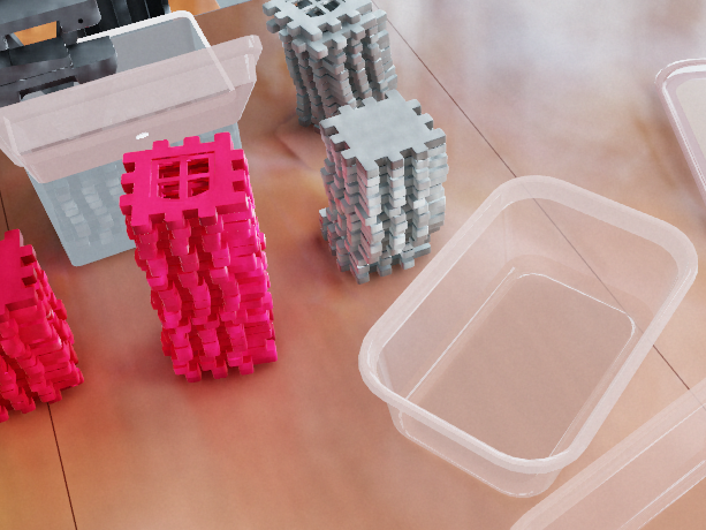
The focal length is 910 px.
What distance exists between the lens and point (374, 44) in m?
0.569

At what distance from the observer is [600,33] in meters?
0.669

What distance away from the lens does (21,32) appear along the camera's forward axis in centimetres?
131.5

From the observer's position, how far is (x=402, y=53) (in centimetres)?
67.0

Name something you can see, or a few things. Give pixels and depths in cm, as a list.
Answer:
- pink tile [238, 234]: 40.1 cm
- plain grey tile [369, 125]: 47.9 cm
- clear plastic bowl [508, 386]: 46.4 cm
- grey grid block [282, 6]: 56.2 cm
- red tile [38, 324]: 42.6 cm

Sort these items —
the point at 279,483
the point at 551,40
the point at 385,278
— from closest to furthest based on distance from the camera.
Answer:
the point at 279,483, the point at 385,278, the point at 551,40

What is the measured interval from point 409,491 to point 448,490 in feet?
0.061

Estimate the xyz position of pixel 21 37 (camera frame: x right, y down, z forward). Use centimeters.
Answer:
(-46.9, -32.1, 130.7)

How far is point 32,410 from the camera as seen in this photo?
0.477 meters

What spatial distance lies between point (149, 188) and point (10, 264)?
3.37 inches

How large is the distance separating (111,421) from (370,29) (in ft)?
0.909

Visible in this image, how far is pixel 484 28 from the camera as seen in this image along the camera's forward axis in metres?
0.684

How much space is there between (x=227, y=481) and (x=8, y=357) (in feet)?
0.400

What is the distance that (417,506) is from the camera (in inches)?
16.69

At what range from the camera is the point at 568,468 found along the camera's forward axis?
43.1 centimetres

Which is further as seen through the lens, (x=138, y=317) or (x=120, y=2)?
(x=120, y=2)

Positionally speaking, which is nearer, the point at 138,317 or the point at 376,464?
the point at 376,464

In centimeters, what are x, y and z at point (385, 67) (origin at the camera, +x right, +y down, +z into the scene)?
(2.1, -12.8, 59.6)
